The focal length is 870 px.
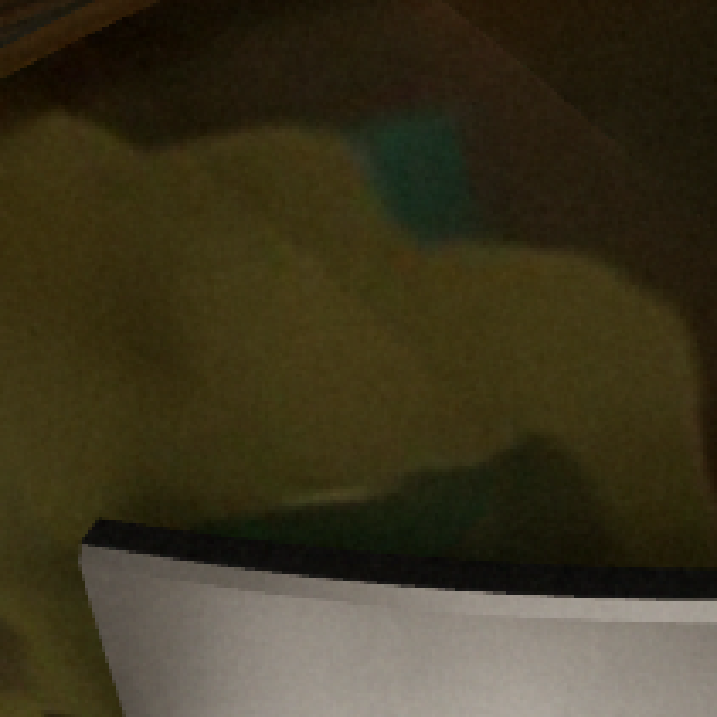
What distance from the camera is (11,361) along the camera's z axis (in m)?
0.101

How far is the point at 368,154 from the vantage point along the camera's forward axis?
0.267 feet

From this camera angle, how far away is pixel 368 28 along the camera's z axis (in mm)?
76

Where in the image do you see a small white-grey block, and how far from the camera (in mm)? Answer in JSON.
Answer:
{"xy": [283, 677], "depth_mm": 98}

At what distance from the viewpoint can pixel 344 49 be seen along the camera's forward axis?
0.077 meters

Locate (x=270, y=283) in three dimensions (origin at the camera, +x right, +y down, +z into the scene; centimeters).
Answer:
(-0.9, -0.8, 8.9)

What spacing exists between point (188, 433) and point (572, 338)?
0.045m

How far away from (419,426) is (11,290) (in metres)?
0.049

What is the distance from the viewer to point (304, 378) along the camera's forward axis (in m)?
0.093

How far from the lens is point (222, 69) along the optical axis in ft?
0.264

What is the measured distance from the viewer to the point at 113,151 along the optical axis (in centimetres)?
8.6

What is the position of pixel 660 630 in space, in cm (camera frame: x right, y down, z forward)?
(3.1, 2.9, 8.5)

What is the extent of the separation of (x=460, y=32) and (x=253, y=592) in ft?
0.203

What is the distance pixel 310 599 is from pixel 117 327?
1.44 inches

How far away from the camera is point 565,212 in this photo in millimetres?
80
